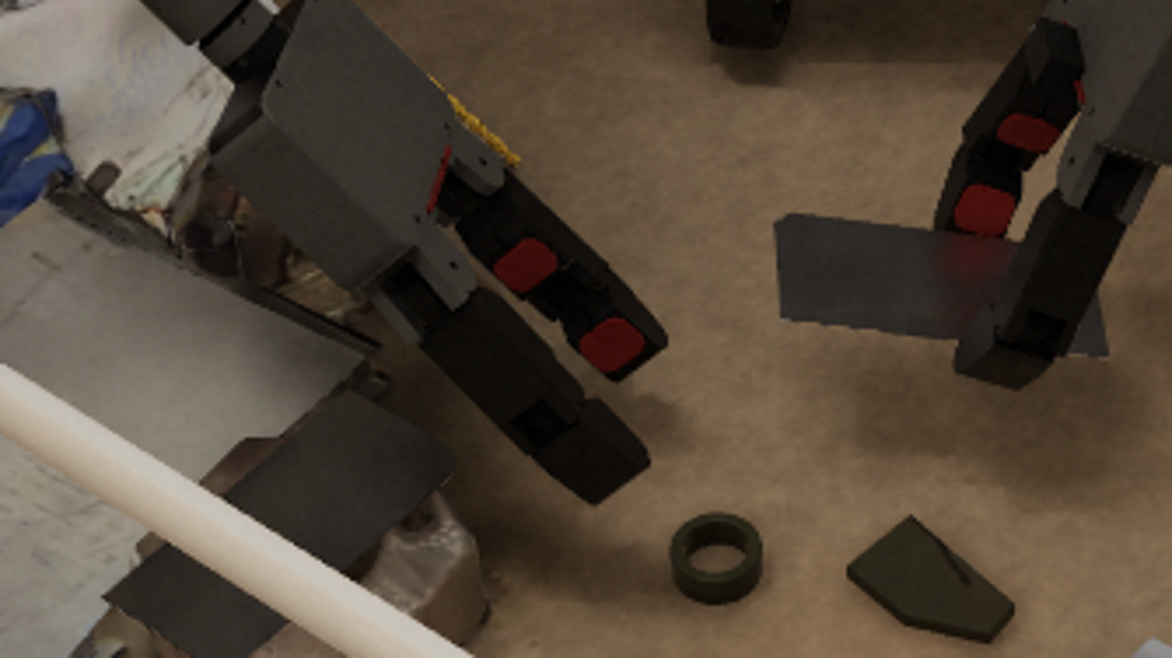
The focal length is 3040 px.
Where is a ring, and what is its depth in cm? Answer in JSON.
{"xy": [729, 589], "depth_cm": 175.3}
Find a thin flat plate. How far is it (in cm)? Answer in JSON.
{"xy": [823, 278], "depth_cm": 176.6}
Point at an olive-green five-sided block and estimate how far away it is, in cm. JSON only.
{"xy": [911, 579], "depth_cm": 176.0}
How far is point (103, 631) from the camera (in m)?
1.749
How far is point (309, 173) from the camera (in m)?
1.583
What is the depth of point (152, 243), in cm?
195.1
